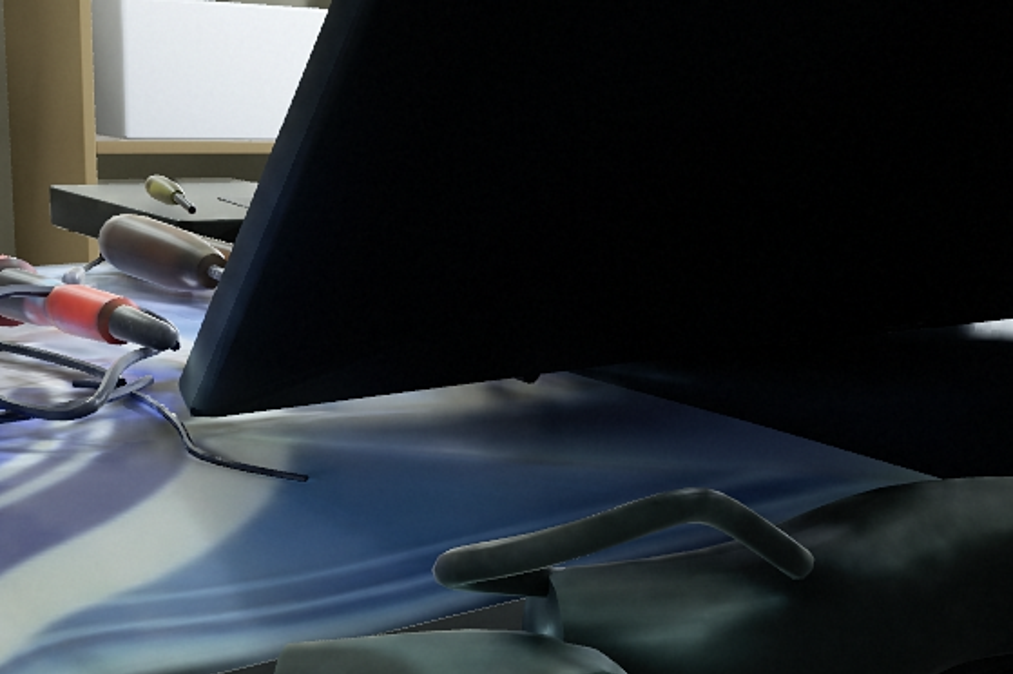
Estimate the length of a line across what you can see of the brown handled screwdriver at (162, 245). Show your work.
Actual size ≈ 3.1 cm
Edge pixels: (150, 282), (170, 224)
Size in the image = √((170 − 150)² + (282 − 224)²) = 61 px
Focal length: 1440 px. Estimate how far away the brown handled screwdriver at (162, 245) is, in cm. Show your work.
Distance = focal length × actual size / size in the image = 1440 × 3.1 / 61 = 73.2 cm
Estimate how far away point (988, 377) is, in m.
0.656
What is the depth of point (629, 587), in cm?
24.2
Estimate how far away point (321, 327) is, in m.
0.463
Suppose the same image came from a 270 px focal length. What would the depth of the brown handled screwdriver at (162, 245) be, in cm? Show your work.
Distance = focal length × actual size / size in the image = 270 × 3.1 / 61 = 13.7 cm
